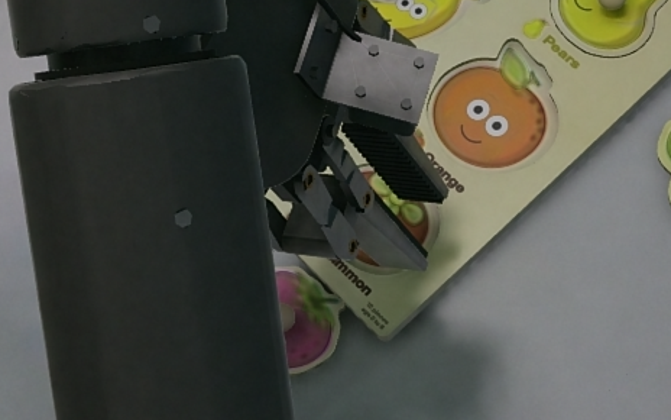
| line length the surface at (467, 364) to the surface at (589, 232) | 7.7 centimetres |
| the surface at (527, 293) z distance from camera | 77.4 centimetres |
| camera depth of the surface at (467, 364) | 76.6 centimetres |
